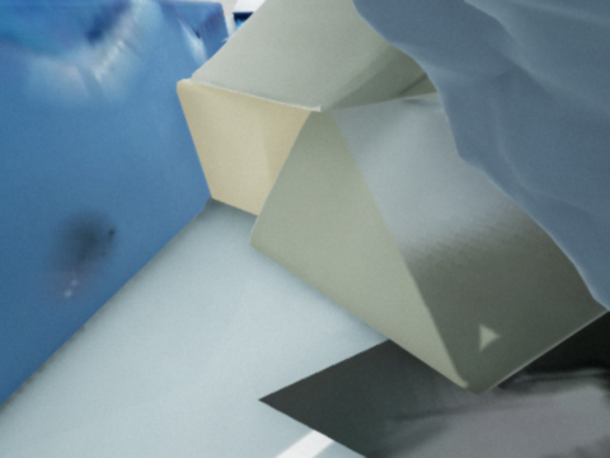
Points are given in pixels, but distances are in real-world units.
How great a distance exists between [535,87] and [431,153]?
4.5cm

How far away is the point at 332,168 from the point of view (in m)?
0.100

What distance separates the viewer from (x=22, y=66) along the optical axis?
81 mm

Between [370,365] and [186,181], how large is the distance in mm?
119

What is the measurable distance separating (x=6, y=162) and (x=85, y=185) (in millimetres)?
20

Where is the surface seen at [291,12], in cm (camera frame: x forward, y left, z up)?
(10.1, 0.4, 7.8)

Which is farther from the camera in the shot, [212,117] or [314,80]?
[212,117]

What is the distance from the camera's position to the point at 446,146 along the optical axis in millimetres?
79

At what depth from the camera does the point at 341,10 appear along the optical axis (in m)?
0.087

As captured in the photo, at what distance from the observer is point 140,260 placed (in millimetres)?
125

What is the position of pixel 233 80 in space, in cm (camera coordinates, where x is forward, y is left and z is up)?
(10.8, 2.6, 5.6)

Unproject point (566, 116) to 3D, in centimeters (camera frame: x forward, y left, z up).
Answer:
(3.5, -3.5, 1.5)

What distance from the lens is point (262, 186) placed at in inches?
5.28

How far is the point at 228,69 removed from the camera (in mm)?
113

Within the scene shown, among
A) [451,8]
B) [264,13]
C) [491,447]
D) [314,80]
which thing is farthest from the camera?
[264,13]

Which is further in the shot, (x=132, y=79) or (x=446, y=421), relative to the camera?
(x=132, y=79)

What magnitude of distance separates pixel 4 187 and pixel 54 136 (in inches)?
0.76

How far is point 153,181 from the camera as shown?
12.6cm

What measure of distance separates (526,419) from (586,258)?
4.8cm

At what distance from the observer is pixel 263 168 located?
0.415 feet

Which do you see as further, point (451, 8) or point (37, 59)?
point (37, 59)

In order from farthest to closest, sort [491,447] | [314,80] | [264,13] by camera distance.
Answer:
[264,13] > [314,80] > [491,447]
